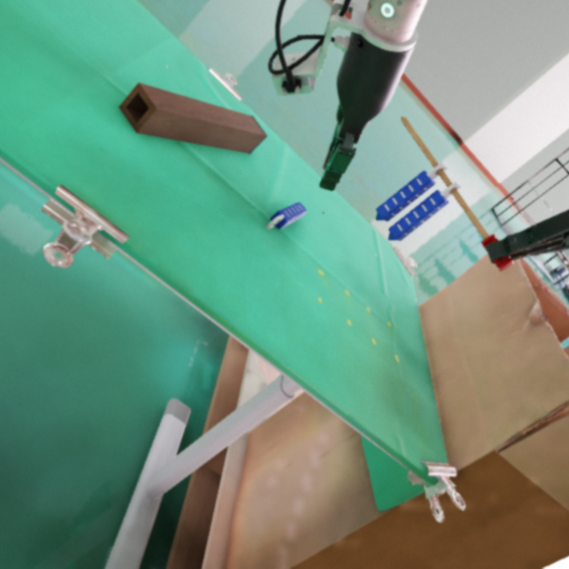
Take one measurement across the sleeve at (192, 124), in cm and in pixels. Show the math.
True size ≈ 6.1 cm
Edges: (187, 142), (199, 100)
Size in pixels = sqrt((199 - 187)^2 + (142 - 100)^2) = 44 px
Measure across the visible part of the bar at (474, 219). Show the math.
True size ≈ 9.6 cm
Edges: (453, 188), (490, 243)
Size in pixels = sqrt((490 - 453)^2 + (243 - 188)^2) = 66 px
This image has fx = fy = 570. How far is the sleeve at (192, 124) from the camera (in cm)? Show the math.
Depth = focal length * true size / size in pixels = 570 * 6.1 / 44 = 79.0 cm
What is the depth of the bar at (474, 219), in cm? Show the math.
Depth = focal length * true size / size in pixels = 570 * 9.6 / 66 = 82.9 cm
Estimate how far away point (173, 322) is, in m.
1.605
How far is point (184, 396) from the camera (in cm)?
145.6
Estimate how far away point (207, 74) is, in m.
1.001
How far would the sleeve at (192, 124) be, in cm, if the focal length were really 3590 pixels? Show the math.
Depth = focal length * true size / size in pixels = 3590 * 6.1 / 44 = 497.7 cm
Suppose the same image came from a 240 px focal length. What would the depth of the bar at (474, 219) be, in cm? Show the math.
Depth = focal length * true size / size in pixels = 240 * 9.6 / 66 = 34.9 cm
